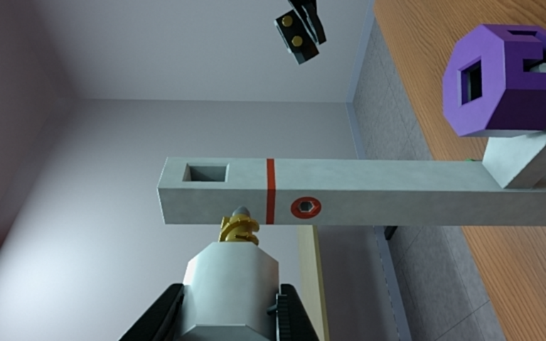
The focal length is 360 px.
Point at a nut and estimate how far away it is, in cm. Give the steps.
Location: (501, 106)
Endpoints: (494, 24), (494, 137)
Size in pixels = 137 - 24 = 113 px
True size ≈ 4.4 cm
Depth = focal length · true size / size in pixels = 360 · 4.4 / 113 = 14.0 cm
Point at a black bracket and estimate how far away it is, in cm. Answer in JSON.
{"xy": [298, 34], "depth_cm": 37.9}
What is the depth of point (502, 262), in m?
0.459
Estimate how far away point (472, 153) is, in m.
0.524
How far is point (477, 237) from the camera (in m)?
0.511
